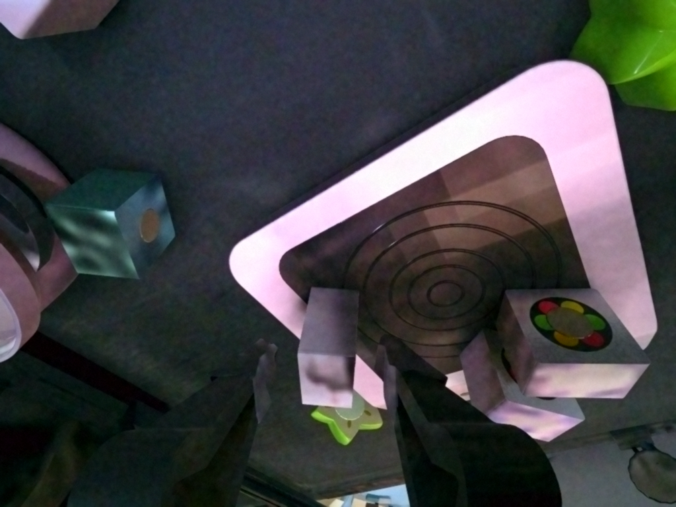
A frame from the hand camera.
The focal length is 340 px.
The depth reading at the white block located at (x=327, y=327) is 0.137 meters.
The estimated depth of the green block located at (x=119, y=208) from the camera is 0.140 meters.
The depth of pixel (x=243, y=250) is 0.148 meters.
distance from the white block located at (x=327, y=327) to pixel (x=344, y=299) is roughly 0.017 meters
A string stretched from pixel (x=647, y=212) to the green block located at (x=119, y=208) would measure 0.235 meters.
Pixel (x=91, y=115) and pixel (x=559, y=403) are 0.237 meters apart.
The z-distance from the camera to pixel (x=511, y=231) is 0.132 meters.
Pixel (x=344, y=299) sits 0.149 meters from the camera.
